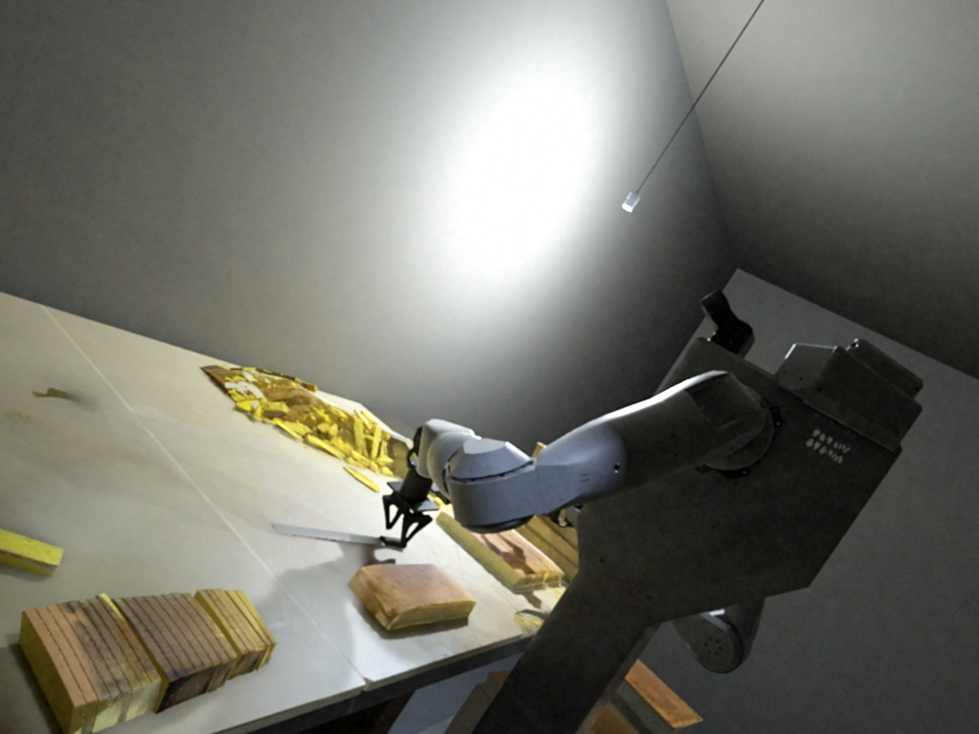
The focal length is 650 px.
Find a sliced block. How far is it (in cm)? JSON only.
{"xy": [82, 690], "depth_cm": 55.0}
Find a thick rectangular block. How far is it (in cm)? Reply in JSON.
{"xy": [410, 598], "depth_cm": 107.9}
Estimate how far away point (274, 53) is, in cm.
151.5
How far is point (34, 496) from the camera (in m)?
0.811
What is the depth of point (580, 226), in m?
2.949
